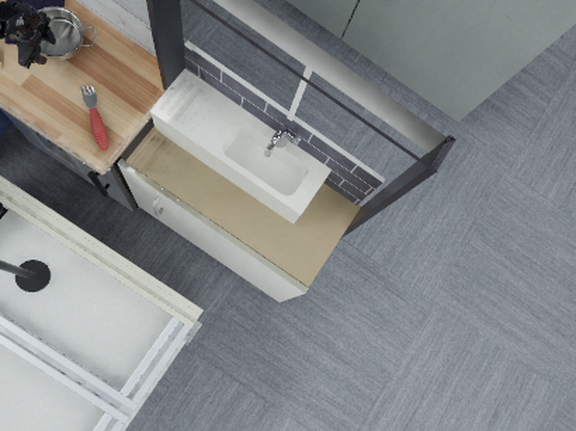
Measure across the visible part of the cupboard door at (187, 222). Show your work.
True span ≈ 47.1 cm
Opposite edges: (125, 179), (294, 296)
Span in pixels = √((294 − 125)² + (296 − 179)²) = 206 px
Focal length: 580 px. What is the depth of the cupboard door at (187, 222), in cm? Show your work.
Distance = focal length × true span ÷ span in pixels = 580 × 47.1 ÷ 206 = 132.6 cm
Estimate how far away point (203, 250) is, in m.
1.64
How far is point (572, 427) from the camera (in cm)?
174.1
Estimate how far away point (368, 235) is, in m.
1.74
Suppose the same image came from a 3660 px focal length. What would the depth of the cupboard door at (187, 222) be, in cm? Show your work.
Distance = focal length × true span ÷ span in pixels = 3660 × 47.1 ÷ 206 = 836.8 cm
